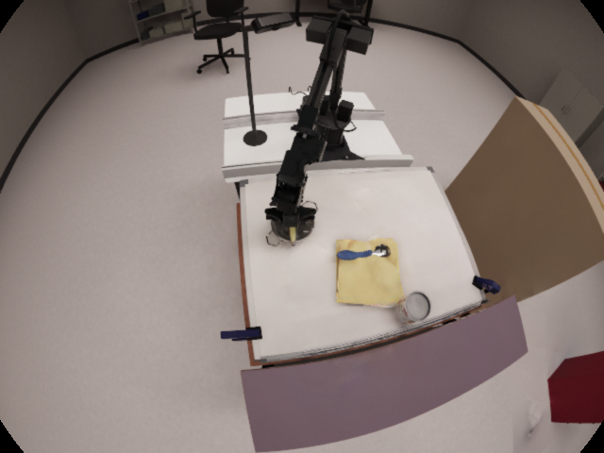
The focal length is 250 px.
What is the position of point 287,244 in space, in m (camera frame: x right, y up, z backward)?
(-0.034, -0.042, -0.565)

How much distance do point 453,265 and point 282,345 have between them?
469 mm

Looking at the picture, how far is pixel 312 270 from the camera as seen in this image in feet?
1.77

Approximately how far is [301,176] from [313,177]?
297mm

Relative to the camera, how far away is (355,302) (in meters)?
0.50

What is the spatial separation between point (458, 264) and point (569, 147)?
822 millimetres

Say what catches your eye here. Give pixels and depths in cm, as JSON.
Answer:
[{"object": "tin can", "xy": [419, 310], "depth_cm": 45.8}, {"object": "blue-handled spoon", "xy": [349, 254], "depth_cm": 53.7}, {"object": "yellow folded cloth", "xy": [378, 288], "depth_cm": 51.7}]

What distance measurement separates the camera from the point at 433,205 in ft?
2.12

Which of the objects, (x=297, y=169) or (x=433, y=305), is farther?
(x=433, y=305)

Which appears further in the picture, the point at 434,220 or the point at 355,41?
the point at 434,220

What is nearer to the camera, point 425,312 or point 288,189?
point 288,189

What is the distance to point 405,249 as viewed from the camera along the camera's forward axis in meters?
0.57

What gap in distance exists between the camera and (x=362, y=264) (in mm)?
541

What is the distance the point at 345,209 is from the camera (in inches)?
24.38

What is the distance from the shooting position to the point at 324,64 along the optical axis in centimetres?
32.9

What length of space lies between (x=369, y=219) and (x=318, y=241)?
0.15m

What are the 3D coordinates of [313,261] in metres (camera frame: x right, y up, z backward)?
(0.026, -0.079, -0.550)

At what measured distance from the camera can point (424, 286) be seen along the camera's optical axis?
532 mm
